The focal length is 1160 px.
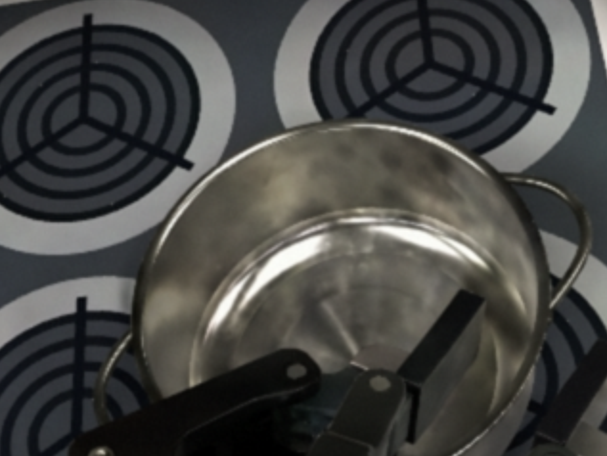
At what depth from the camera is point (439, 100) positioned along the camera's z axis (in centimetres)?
42.7

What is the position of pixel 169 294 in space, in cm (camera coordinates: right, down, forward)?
(-4.1, 2.0, 36.1)

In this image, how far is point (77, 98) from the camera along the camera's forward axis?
45.8 centimetres

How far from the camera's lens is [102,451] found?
23.9 cm

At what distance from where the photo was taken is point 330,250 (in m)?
0.402

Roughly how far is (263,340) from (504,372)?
8.2 centimetres

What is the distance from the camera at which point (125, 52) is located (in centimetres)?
46.5

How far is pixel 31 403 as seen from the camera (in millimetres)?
394

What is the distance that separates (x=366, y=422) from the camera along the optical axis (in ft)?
0.811

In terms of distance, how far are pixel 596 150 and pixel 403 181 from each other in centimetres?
7.6

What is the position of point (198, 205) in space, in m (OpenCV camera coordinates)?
(-0.032, -0.007, 0.361)

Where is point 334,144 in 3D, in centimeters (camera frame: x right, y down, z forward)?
(1.0, -2.6, 36.7)

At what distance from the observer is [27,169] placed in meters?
0.445

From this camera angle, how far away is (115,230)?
1.389ft

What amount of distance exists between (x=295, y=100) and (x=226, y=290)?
0.276ft
